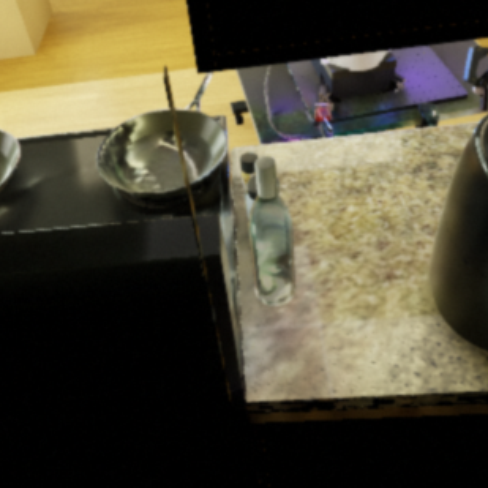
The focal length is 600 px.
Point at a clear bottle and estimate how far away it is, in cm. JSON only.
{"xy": [269, 283], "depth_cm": 96.9}
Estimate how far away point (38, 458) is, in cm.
108.6
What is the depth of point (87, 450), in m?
1.056
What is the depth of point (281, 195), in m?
1.205
